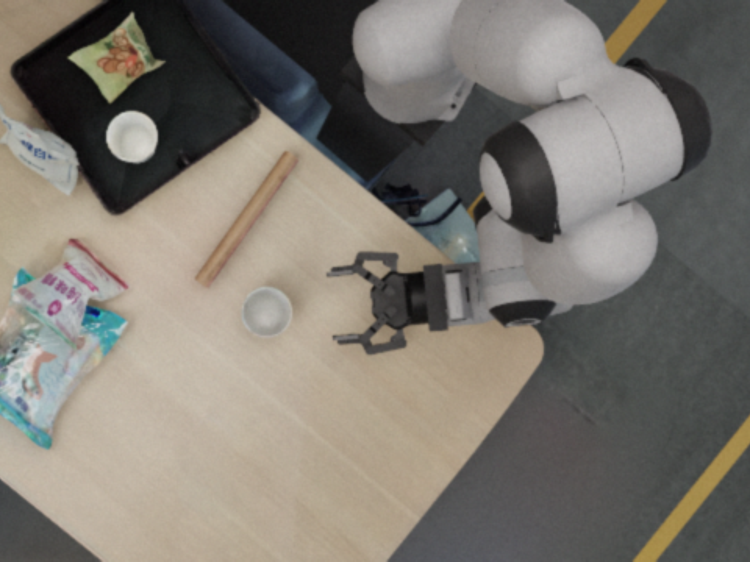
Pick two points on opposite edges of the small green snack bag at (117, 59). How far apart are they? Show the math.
Physical size ≈ 9.6 cm
Endpoints: (92, 77), (145, 41)
Size in pixels = √((145 - 92)² + (77 - 41)²) = 64 px
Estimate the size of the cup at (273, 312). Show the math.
Physical size ≈ 7.5 cm
Endpoints: (241, 312), (291, 312)
Size in pixels = 291 - 241 = 50 px
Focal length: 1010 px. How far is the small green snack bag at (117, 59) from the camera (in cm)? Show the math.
Distance = focal length · physical size / size in pixels = 1010 · 9.6 / 64 = 151.5 cm
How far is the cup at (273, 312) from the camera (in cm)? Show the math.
Distance = focal length · physical size / size in pixels = 1010 · 7.5 / 50 = 151.5 cm
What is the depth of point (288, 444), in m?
1.548
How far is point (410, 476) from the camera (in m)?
1.555
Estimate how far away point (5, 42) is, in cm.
154.1
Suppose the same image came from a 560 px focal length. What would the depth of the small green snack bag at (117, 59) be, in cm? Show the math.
Distance = focal length · physical size / size in pixels = 560 · 9.6 / 64 = 84.0 cm
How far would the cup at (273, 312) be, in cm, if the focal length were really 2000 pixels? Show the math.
Distance = focal length · physical size / size in pixels = 2000 · 7.5 / 50 = 300.0 cm
